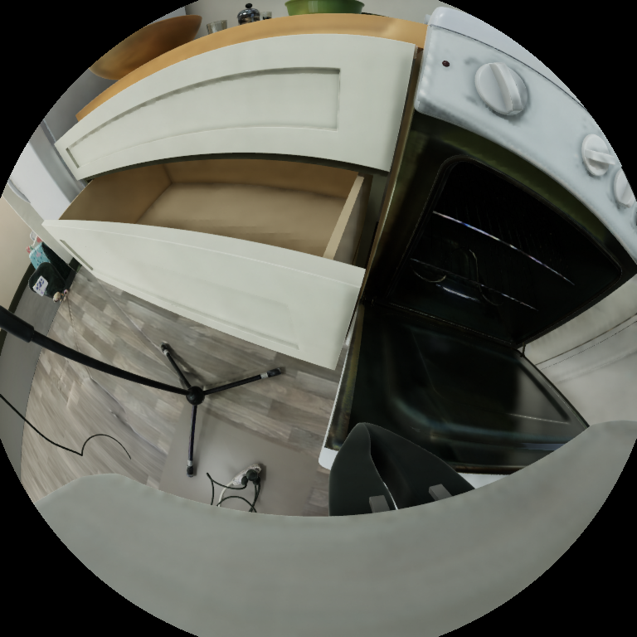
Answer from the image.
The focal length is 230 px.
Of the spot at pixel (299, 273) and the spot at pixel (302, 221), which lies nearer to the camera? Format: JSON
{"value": "spot at pixel (299, 273)"}
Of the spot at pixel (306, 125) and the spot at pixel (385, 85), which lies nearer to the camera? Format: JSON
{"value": "spot at pixel (385, 85)"}
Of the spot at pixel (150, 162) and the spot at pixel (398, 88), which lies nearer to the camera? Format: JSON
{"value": "spot at pixel (398, 88)"}
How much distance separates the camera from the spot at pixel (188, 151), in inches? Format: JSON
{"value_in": 10.2}
